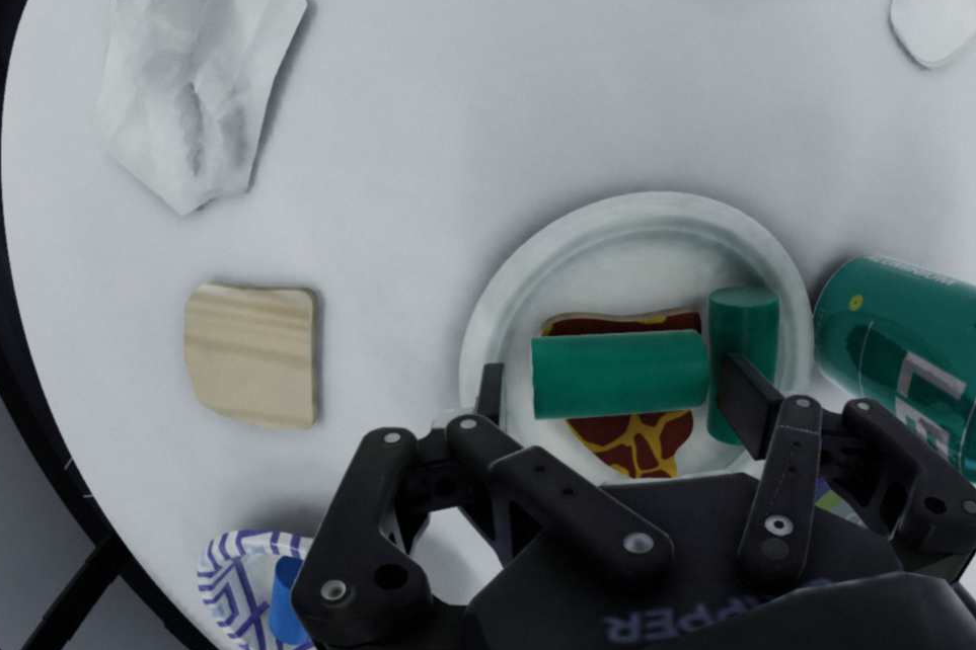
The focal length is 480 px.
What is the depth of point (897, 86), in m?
0.167
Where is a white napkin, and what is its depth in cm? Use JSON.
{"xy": [163, 116], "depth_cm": 13.4}
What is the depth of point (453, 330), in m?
0.189
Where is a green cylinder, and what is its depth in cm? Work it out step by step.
Location: (624, 370)
Edges: (531, 378), (709, 370)
Size in the image = √((709 − 531)² + (378 − 370)²) = 178 px
Physical size ≈ 6.1 cm
Distance = focal length × physical size / size in the image = 480 × 6.1 / 178 = 16.4 cm
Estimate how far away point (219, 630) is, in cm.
24.8
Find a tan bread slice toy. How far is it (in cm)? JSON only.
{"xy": [254, 333], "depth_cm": 17.8}
